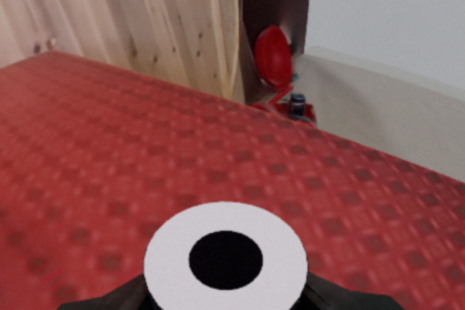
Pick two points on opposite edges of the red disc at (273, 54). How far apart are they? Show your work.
Real span ≈ 44.4 cm
Edge pixels: (266, 24), (282, 88)
Span in pixels = √((282 − 266)² + (88 − 24)²) = 66 px
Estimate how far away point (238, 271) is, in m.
0.06
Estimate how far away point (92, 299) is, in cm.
4.3
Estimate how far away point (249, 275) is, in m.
0.06
